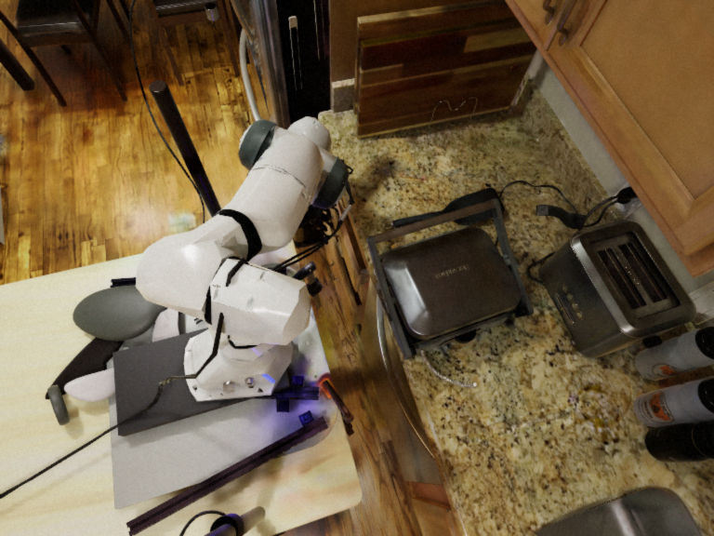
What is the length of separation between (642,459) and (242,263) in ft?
3.207

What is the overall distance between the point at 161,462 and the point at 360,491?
1.311 feet

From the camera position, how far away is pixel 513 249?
1.174m

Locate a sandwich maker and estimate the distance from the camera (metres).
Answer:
[478,299], 0.946 metres

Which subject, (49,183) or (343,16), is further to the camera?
(49,183)

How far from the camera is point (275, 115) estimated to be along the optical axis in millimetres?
1375

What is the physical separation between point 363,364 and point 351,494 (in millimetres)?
1063

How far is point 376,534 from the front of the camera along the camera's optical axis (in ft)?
5.366

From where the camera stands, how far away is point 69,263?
206.5 centimetres

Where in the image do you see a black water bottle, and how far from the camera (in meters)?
(681, 437), 0.860 meters

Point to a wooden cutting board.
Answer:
(429,63)

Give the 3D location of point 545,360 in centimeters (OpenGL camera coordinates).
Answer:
(45.8, -22.5, -104.4)

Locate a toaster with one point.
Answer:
(606, 301)

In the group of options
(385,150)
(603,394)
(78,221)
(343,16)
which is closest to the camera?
(603,394)

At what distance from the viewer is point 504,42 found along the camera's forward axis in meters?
1.138

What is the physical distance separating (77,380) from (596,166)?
134.2 cm

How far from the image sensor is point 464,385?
96.3 cm

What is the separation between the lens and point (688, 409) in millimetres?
846

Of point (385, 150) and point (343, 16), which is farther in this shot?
point (385, 150)

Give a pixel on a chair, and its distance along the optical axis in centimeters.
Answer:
(77, 20), 216.0 centimeters

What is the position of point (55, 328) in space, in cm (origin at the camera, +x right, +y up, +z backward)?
(-68.0, -13.7, -96.7)

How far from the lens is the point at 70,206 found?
86.73 inches
